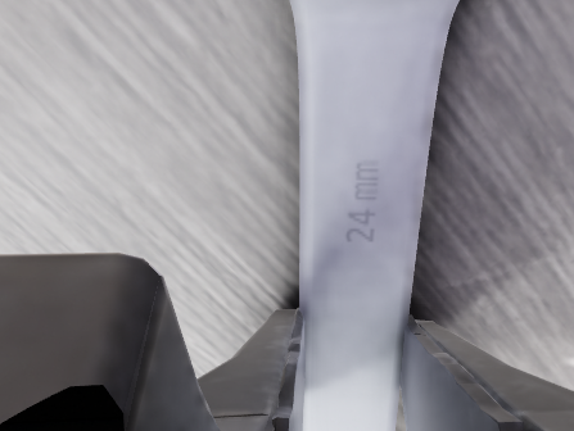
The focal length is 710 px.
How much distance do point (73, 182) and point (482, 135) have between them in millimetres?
68

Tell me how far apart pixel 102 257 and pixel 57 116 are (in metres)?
0.10

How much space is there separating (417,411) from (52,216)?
0.229 feet

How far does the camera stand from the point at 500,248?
0.12m

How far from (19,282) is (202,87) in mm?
94

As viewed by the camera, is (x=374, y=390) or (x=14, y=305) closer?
(x=14, y=305)

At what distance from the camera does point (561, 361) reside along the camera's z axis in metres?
0.14

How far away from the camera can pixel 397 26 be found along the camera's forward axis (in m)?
0.10

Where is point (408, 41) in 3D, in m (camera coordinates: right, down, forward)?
(0.017, -0.024, 0.098)

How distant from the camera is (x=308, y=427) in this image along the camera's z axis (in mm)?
139

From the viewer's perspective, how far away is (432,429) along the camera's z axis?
0.10 m

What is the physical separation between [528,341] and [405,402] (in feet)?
0.09

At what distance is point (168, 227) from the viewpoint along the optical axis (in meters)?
0.12

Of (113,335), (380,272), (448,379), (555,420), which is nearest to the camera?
(113,335)

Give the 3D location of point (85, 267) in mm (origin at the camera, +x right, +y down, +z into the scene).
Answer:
(-6, 1, 20)

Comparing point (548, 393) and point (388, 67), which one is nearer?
point (548, 393)

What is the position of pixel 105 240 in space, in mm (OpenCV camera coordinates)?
(-32, 4, 125)

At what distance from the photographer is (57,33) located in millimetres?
106

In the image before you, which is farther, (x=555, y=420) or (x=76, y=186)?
(x=76, y=186)

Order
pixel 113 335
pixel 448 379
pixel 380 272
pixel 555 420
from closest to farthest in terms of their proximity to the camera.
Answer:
pixel 113 335 < pixel 555 420 < pixel 448 379 < pixel 380 272

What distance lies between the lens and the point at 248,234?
124 millimetres

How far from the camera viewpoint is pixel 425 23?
0.10 m
